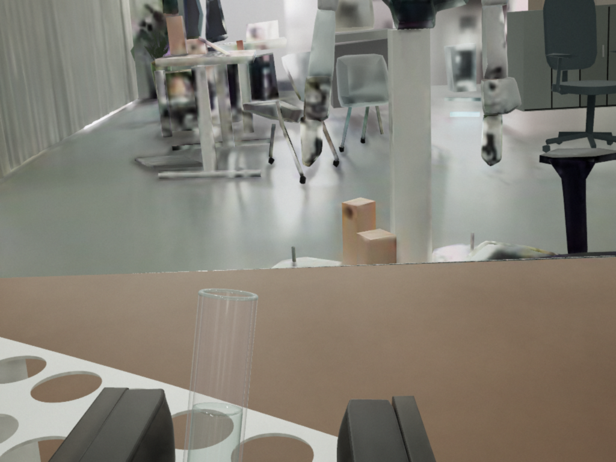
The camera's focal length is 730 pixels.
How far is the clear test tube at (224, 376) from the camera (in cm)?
17.3
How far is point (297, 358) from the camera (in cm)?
48.3
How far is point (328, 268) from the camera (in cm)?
65.8
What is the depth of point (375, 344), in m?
0.501
